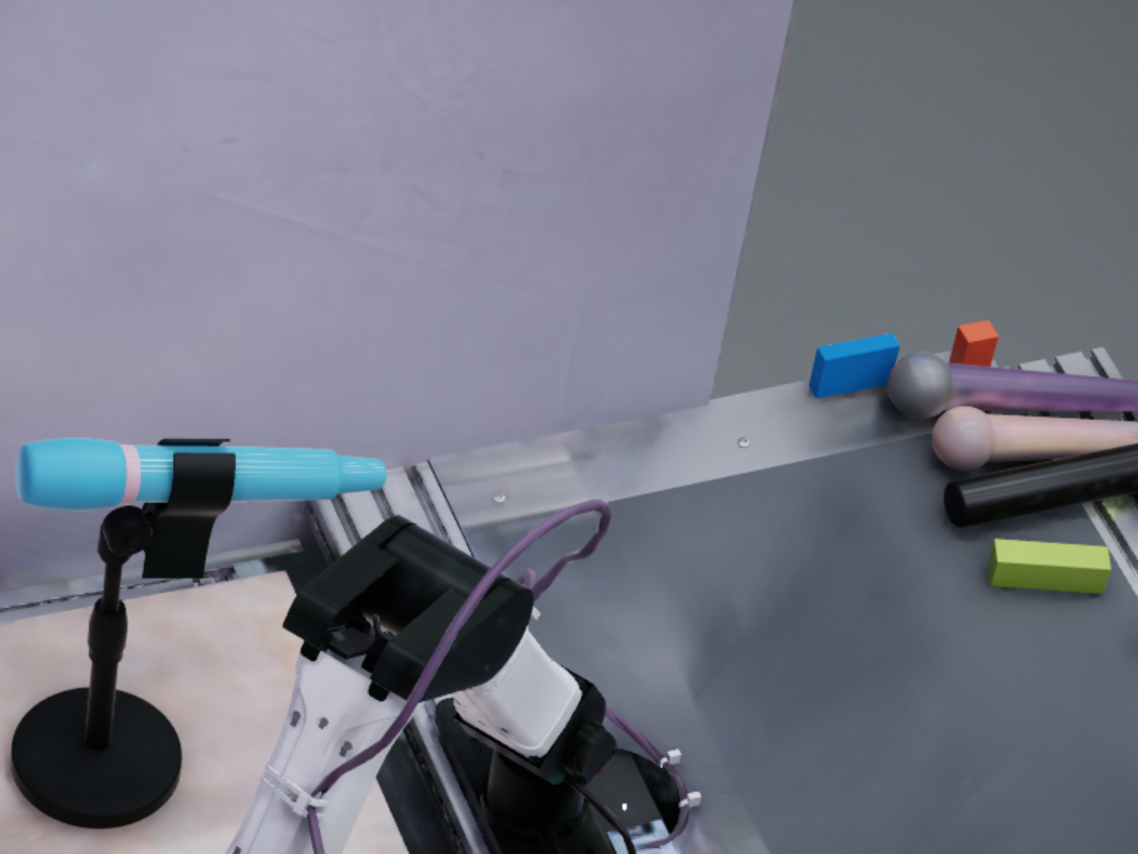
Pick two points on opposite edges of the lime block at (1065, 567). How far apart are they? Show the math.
Actual size ≈ 8.4 cm
Edge pixels: (988, 562), (1111, 570)
Size in the image = sqrt((1111 - 988)^2 + (570 - 562)^2) = 123 px
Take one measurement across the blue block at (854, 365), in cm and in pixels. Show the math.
Actual size ≈ 6.3 cm
Edge pixels: (810, 374), (896, 357)
Size in the image = sqrt((896 - 810)^2 + (374 - 357)^2) = 88 px
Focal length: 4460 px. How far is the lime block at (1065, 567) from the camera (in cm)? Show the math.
Depth = focal length * actual size / size in the image = 4460 * 8.4 / 123 = 304.6 cm
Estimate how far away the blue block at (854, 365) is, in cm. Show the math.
Depth = focal length * actual size / size in the image = 4460 * 6.3 / 88 = 319.3 cm
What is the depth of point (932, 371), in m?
3.18
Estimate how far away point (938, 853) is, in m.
2.93
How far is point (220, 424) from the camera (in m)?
3.04
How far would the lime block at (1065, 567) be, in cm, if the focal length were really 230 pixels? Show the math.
Depth = focal length * actual size / size in the image = 230 * 8.4 / 123 = 15.7 cm
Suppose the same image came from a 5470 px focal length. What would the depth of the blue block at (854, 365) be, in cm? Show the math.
Depth = focal length * actual size / size in the image = 5470 * 6.3 / 88 = 391.6 cm
